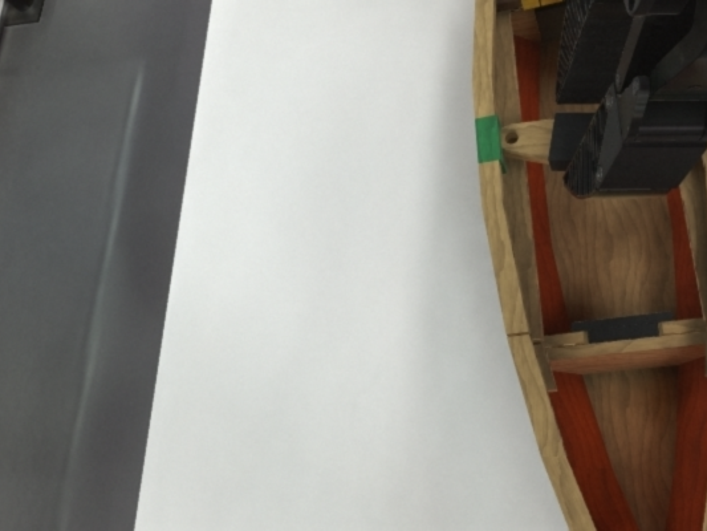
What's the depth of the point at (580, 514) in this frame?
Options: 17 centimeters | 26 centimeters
26 centimeters

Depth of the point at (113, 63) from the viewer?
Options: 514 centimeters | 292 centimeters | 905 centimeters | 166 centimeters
166 centimeters

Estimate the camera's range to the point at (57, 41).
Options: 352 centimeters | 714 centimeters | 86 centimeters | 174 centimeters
174 centimeters

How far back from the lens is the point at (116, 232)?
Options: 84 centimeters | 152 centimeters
152 centimeters

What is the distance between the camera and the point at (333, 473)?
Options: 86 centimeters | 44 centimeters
44 centimeters

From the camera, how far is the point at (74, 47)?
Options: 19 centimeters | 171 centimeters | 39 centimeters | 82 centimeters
171 centimeters

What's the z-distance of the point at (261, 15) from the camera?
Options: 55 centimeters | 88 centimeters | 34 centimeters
55 centimeters

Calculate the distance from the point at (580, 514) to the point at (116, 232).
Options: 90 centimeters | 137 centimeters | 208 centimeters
137 centimeters

